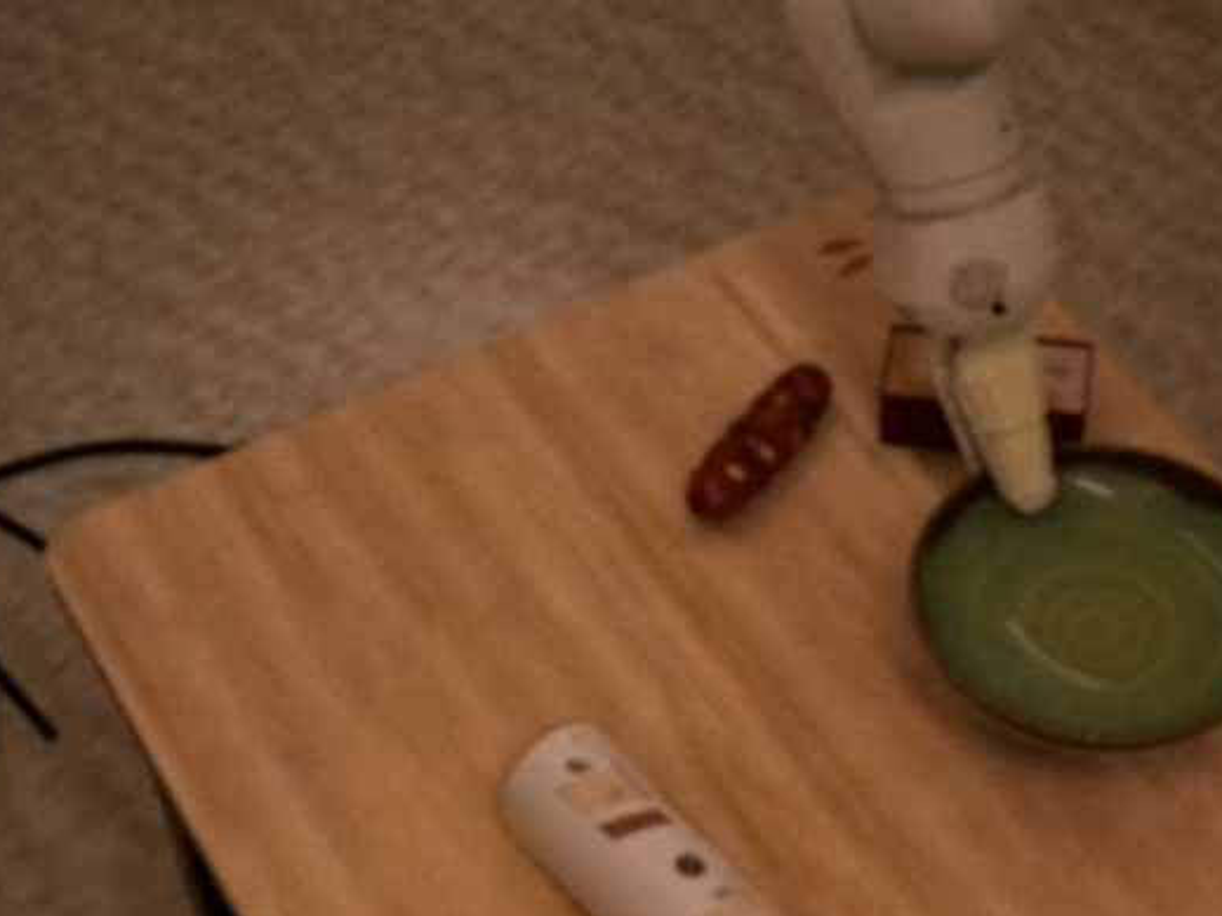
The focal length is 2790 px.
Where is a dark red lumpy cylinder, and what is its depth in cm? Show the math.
Position in the image: (771, 425)
Edge pixels: (734, 418), (787, 470)
Size in pixels = sqrt((787 - 734)^2 + (470 - 418)^2) = 74 px
Real size: about 4.3 cm
Depth = focal length * real size / size in pixels = 2790 * 4.3 / 74 = 162.1 cm
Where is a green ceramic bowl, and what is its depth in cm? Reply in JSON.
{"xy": [1105, 596], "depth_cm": 148.0}
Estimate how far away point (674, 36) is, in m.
2.578
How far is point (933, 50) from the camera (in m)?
1.371
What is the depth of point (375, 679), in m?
1.519
